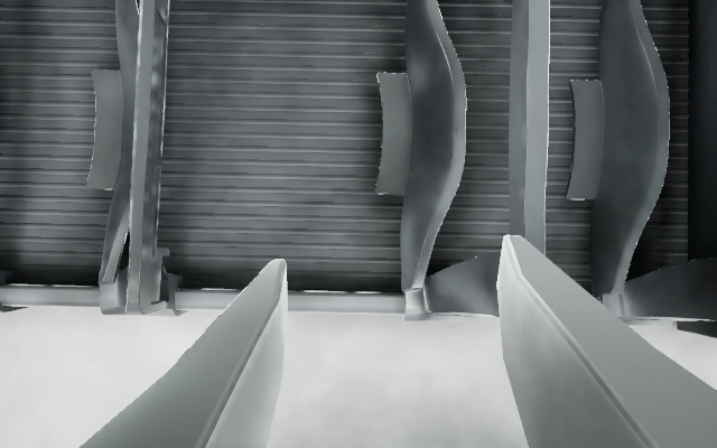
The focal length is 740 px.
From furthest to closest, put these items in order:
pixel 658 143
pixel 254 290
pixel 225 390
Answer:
1. pixel 658 143
2. pixel 254 290
3. pixel 225 390

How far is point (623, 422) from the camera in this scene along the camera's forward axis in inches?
3.22

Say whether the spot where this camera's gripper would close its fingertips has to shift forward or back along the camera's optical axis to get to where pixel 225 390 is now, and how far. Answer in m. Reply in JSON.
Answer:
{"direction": "back", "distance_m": 0.038}

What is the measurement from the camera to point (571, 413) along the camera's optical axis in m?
0.096

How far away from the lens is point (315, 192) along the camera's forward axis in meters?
0.236

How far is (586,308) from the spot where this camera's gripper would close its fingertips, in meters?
0.037

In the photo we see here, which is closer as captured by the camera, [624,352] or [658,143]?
[624,352]

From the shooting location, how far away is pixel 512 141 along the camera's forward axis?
0.577 feet

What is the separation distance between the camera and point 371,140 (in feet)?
0.775

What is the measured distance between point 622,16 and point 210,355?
0.583 ft

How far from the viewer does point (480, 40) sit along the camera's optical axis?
0.237m

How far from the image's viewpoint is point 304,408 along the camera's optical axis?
24.0 centimetres

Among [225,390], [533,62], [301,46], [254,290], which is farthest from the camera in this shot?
[301,46]

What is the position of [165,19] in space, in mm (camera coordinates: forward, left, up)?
(179, 47, 49)

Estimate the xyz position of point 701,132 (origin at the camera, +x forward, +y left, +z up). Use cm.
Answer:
(22.6, -10.5, 2.8)

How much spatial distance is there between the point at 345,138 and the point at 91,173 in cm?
8.0

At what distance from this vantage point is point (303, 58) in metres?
0.237

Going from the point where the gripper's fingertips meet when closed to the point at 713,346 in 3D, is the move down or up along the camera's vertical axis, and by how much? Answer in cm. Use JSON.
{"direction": "down", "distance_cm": 3.0}

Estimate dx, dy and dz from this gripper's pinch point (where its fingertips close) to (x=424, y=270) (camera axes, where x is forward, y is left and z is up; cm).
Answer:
(8.6, -1.3, -0.4)

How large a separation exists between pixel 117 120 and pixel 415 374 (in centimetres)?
12.5

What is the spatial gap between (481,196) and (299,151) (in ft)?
0.195

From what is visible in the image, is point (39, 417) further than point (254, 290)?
Yes

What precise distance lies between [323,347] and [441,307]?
0.048m

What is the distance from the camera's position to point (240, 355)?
98 mm

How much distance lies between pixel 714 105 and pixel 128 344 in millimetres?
196

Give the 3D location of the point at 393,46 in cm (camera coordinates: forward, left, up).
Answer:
(23.7, -1.1, 5.7)

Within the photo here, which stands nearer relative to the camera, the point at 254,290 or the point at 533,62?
the point at 254,290
